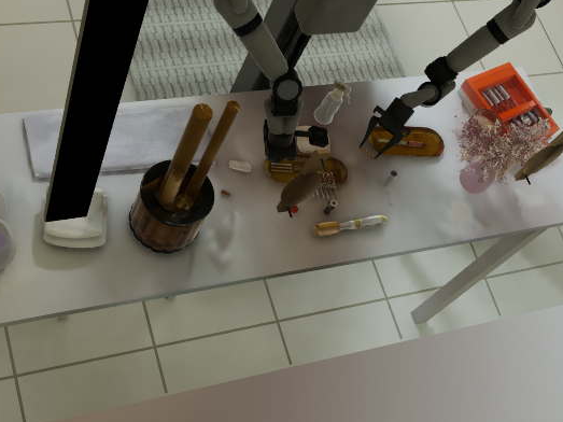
what is distance of the surface at (x=399, y=242) to the camera
I need it in m. Number only.
2.13

The long golden-brown rod at (x=222, y=130) — depth (m)? Number only.
1.62

Now find how far the long golden-brown rod at (x=222, y=130) is from the surface at (x=270, y=363). I need it in m. Number only.
1.35

Measure the straight-line distance from the surface at (x=266, y=361) to the surface at (x=216, y=67). I need it in m. Number only.
1.11

Order the surface at (x=216, y=67) and the surface at (x=266, y=361) by distance to the camera: which is closest?
surface at (x=266, y=361)

What depth does the camera see the surface at (x=38, y=357) at (m)? Number only.
2.60

